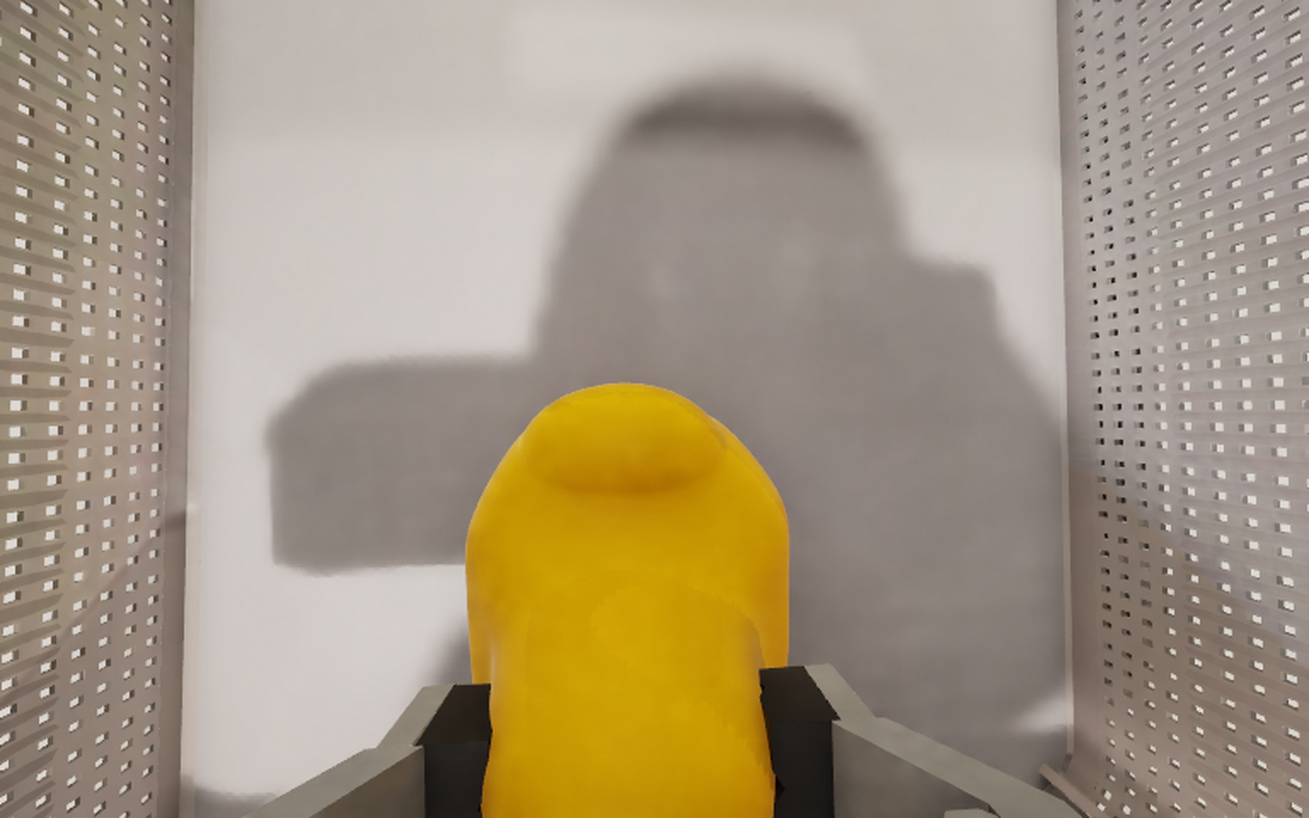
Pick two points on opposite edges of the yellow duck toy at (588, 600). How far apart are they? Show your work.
True size ≈ 6.2 cm
Opposite edges: (467, 600), (789, 600)
Size in the image = 789 - 467 = 322 px
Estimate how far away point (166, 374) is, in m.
0.12
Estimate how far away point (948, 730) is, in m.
0.14
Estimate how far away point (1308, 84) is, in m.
0.10
